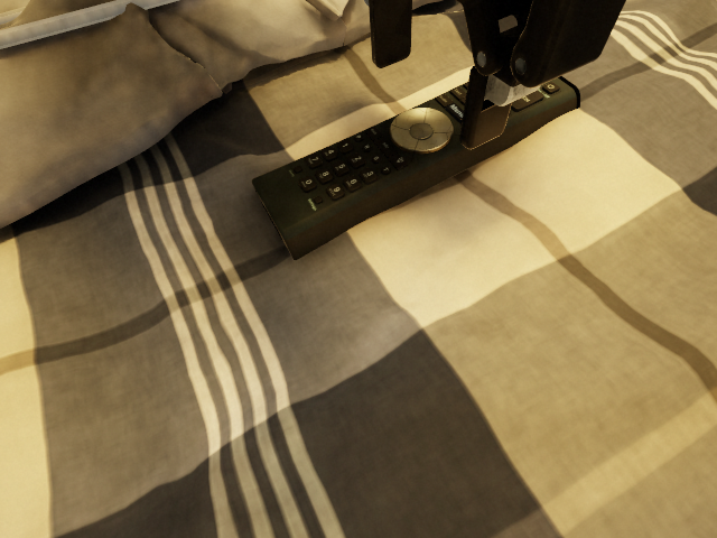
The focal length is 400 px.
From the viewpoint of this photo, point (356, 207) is 202 mm away.
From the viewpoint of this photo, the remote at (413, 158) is 207 mm away.
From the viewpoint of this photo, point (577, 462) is 133 mm away.
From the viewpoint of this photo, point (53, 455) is 157 mm away.
